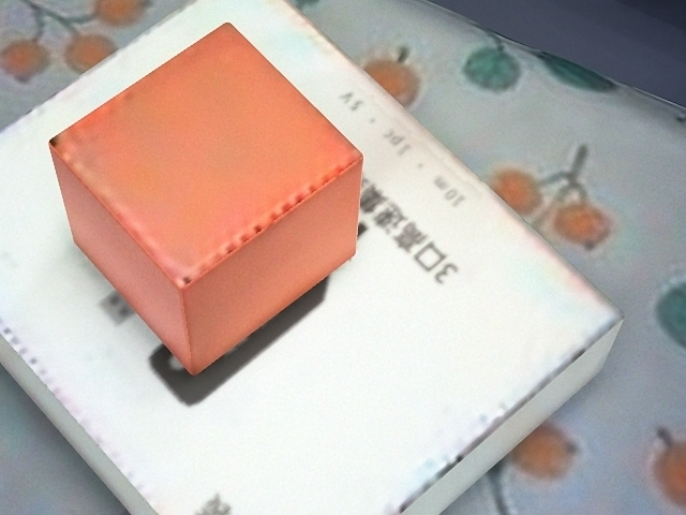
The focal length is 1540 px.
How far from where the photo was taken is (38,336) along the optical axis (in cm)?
52.0

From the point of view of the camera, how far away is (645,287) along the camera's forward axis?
589 millimetres

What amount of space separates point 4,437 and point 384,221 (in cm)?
15.7

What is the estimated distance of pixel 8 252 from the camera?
0.535 m

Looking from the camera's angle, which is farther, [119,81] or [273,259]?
[119,81]

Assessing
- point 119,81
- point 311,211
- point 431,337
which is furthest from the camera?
point 119,81

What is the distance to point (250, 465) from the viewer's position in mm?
501

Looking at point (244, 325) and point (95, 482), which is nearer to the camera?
point (244, 325)

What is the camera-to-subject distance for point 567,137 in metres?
0.620

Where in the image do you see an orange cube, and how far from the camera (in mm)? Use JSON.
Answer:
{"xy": [188, 224], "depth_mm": 466}

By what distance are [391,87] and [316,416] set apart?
0.173 metres

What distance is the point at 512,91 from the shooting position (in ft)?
2.065

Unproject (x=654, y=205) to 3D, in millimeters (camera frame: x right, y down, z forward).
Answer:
(123, -21, 606)

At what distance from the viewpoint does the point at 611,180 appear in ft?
2.004

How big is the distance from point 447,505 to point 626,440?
0.234 ft

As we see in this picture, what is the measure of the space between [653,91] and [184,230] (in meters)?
0.470

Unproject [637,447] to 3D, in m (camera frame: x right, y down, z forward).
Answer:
(0.107, 0.069, 0.558)

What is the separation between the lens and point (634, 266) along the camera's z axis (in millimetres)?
593
